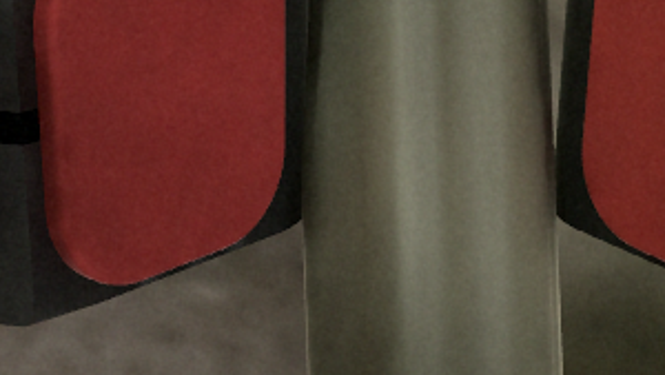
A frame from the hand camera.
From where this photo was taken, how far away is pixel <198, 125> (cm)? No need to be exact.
It's 13 cm away.
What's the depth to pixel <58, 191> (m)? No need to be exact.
Close to 0.12 m.
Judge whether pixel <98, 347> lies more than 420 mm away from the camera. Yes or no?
No
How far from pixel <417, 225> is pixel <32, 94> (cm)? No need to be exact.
I'd say 4 cm.
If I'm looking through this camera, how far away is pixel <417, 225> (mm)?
It's 136 mm away.
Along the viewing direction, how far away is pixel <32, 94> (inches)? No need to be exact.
Approximately 5 in.
